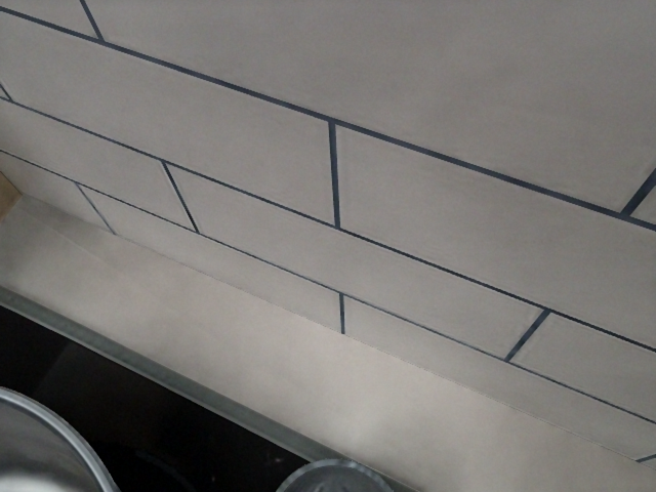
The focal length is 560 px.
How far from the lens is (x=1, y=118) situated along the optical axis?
16.8 centimetres

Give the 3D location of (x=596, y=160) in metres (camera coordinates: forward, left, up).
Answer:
(0.078, -0.038, 0.012)

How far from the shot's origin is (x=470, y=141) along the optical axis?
0.284ft

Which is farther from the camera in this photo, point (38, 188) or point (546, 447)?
point (38, 188)

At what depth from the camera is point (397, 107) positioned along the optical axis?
0.087 metres

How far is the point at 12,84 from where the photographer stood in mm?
144

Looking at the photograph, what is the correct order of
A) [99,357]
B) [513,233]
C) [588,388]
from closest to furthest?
[513,233], [588,388], [99,357]

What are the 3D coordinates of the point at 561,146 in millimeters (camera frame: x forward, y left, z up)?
(79, -33, 14)

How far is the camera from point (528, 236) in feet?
0.328

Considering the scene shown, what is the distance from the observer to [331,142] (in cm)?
10.3

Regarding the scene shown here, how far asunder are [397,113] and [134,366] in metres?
0.139

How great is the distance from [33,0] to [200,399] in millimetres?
123

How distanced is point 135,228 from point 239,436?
82 millimetres

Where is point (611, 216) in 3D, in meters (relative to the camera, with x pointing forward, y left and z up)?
(0.086, -0.044, 0.005)

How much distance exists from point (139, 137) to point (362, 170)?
63mm

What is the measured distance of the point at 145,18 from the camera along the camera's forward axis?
0.097 metres

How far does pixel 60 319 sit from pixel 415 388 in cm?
12.7

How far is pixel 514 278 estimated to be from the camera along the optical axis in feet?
0.374

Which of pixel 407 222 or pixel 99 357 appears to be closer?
pixel 407 222

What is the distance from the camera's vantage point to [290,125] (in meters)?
0.104

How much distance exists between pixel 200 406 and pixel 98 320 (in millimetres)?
53

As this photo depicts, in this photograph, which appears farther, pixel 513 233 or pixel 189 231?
pixel 189 231

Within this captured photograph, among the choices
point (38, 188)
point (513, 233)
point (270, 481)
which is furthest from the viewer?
point (38, 188)
